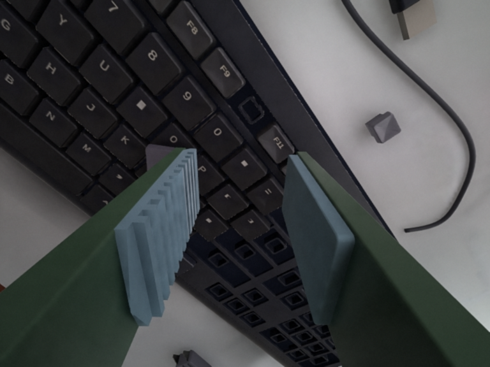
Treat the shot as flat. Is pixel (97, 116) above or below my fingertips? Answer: Above.
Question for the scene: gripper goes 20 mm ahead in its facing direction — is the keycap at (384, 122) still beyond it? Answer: Yes.
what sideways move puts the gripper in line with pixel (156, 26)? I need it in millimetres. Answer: 33 left
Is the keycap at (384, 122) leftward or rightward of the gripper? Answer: right
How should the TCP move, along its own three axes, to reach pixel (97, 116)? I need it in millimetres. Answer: 65 left; 19 up; 30 forward
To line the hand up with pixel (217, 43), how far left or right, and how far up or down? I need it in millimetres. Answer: 10 left; 48 up
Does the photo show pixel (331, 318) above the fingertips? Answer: No.
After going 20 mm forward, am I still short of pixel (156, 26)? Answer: Yes.
